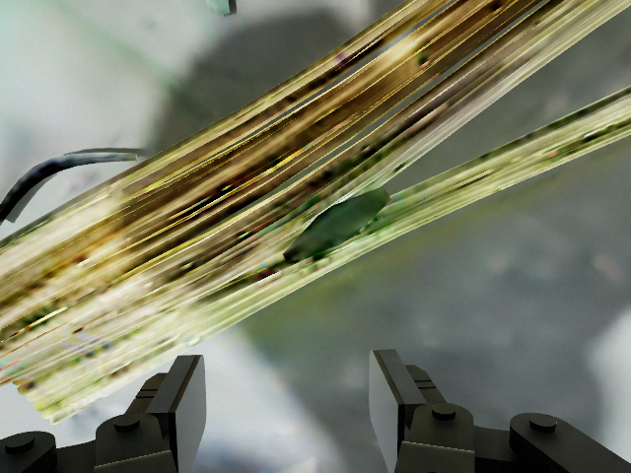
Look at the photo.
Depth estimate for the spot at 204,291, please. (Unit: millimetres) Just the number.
217
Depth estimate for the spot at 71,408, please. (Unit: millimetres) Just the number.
238
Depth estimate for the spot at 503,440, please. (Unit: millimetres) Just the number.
109
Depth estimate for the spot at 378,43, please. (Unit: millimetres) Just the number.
188
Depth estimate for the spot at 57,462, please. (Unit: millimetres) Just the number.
103
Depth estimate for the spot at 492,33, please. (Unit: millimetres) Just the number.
186
